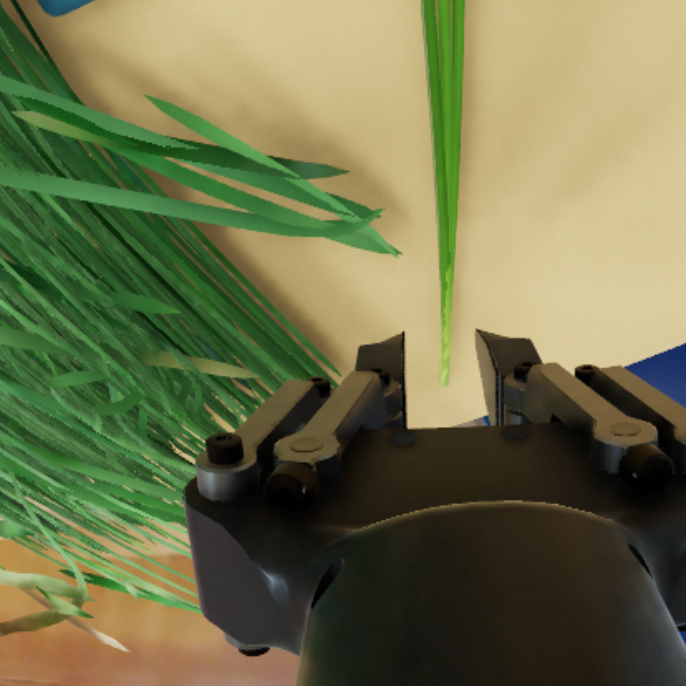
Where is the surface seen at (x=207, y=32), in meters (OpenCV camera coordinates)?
(-0.035, -0.076, 0.183)

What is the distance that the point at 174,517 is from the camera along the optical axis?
0.282m

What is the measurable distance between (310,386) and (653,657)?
0.095 metres

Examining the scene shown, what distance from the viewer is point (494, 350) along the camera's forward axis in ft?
0.631

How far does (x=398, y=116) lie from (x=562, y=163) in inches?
1.98

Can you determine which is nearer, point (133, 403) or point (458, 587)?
point (458, 587)

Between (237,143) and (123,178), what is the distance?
0.037 meters

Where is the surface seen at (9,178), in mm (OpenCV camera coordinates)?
(-81, -36, 177)

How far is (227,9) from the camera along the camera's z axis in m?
0.177

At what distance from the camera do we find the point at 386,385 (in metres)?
0.170

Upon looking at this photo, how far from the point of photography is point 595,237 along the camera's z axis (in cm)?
24.1

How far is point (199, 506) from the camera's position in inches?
4.81

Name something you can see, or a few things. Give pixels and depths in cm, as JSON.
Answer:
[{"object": "green chive stalk", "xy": [449, 17], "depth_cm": 17.2}]

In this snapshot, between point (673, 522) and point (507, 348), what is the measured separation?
87 mm

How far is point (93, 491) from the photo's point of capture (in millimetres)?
258

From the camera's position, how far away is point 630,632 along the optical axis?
7.4 cm
